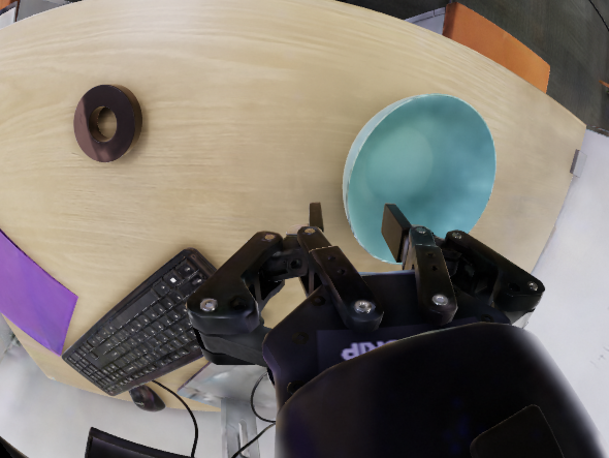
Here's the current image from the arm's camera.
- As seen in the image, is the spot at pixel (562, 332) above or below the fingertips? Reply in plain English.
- The spot at pixel (562, 332) appears below the fingertips in the image.
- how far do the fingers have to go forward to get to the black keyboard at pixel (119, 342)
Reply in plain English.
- Estimated 4.8 cm.
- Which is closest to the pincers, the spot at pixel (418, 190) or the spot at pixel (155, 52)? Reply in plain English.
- The closer one is the spot at pixel (418, 190).
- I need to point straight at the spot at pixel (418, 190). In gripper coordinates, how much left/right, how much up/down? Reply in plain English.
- You'd move 10.3 cm right and 3.1 cm down.
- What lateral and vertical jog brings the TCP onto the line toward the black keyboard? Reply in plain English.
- Roughly 32.3 cm left and 23.0 cm down.
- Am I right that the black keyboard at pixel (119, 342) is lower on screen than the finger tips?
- Yes.
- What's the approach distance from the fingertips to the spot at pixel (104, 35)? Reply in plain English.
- 7.0 cm more.
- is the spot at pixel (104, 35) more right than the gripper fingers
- no
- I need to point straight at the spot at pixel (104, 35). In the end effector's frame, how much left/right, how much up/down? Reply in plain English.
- Shift 22.5 cm left and 16.0 cm up.
